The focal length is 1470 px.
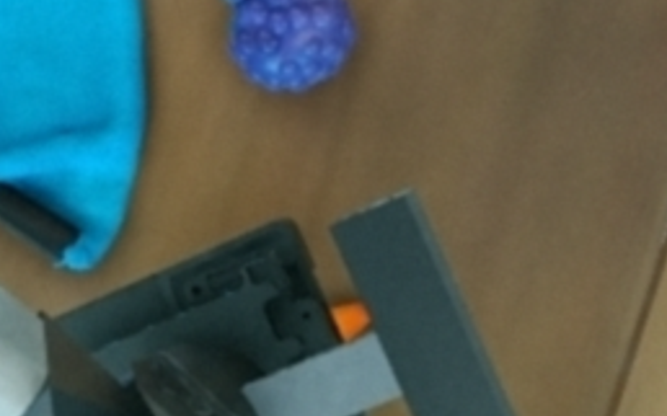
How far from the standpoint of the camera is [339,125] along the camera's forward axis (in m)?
0.66

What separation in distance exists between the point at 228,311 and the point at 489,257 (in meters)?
0.21

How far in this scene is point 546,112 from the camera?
662 millimetres

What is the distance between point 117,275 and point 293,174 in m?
0.09

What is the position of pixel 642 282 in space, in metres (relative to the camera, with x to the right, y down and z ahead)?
(0.138, 0.033, 0.665)

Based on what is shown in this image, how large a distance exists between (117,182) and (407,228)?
244 millimetres

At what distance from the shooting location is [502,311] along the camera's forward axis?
2.178ft

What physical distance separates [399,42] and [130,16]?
0.12 metres

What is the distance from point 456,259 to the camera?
66.3 cm

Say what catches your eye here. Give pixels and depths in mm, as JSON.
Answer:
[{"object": "purple toy berry", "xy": [280, 3], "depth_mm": 614}]

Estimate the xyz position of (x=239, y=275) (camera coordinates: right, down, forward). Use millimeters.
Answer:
(-32, 23, 499)

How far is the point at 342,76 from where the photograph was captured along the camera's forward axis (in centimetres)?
66.0

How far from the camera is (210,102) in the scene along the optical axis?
65.9 cm

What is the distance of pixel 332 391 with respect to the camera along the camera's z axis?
44.8 centimetres

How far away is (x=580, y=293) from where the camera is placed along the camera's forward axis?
66.4 cm
